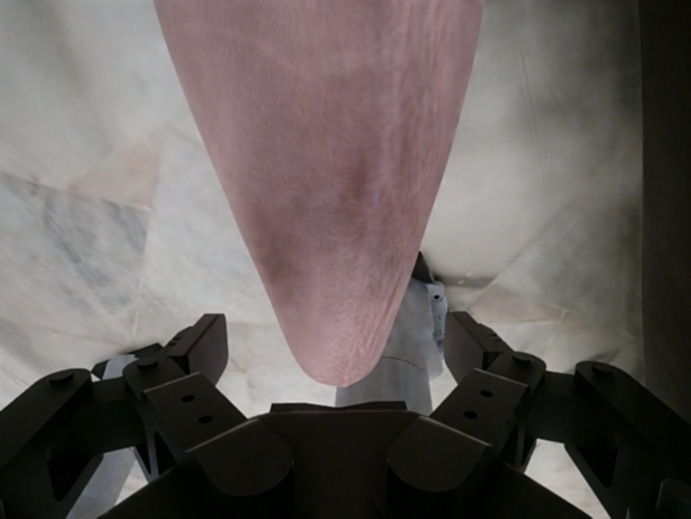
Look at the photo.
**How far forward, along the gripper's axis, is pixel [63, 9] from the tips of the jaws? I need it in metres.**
0.279 metres

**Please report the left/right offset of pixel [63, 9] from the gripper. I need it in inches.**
Left by 10.5 inches

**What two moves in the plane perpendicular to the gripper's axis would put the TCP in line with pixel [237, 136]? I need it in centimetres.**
Left by 3.7 centimetres, up by 7.6 centimetres

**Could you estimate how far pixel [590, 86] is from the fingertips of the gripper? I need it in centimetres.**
39.1 centimetres

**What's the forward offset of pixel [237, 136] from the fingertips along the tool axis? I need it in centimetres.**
0.8 centimetres

